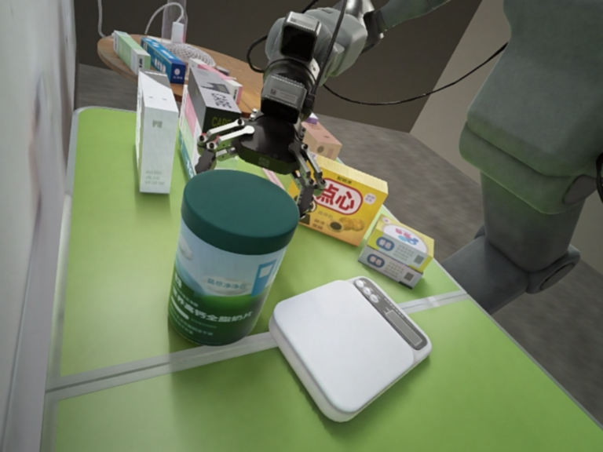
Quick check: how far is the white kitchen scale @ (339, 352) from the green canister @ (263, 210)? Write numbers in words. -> eighteen centimetres
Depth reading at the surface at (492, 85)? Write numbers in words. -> fifty-one centimetres
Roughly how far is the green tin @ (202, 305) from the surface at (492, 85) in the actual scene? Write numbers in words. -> fifty-four centimetres
